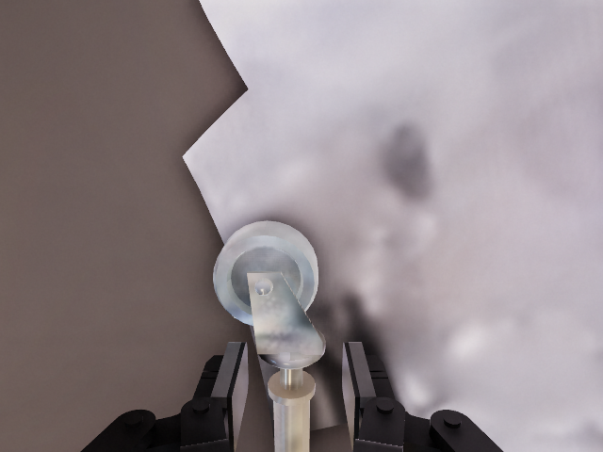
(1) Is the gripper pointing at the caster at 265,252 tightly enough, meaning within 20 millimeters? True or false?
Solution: false
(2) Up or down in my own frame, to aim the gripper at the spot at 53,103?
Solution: up
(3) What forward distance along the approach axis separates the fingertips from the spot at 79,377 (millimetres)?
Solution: about 25 millimeters
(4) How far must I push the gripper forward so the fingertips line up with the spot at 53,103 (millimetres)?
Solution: about 37 millimeters
